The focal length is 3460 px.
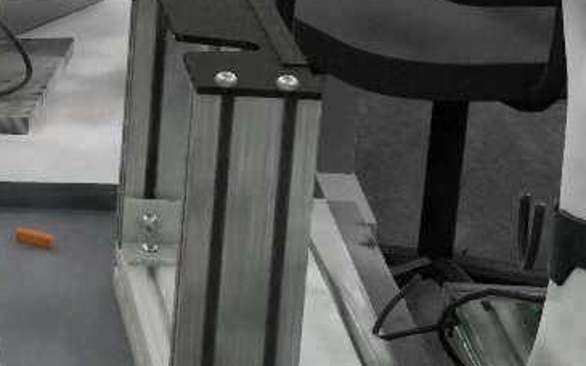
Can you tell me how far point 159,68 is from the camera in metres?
2.573

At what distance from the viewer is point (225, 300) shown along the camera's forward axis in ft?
7.266

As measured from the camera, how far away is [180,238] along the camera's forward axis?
222.5cm

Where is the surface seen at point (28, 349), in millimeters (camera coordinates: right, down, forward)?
(-189, 119, 2470)

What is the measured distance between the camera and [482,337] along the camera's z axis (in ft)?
8.643

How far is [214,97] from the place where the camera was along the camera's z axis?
2.176 m

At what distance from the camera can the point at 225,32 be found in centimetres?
231.5

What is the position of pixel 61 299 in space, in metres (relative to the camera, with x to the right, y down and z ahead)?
(-0.173, 0.087, 2.590)

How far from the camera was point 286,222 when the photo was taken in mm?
2206

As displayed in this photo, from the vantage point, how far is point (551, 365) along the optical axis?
2.496 metres

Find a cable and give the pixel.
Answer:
[501, 292]
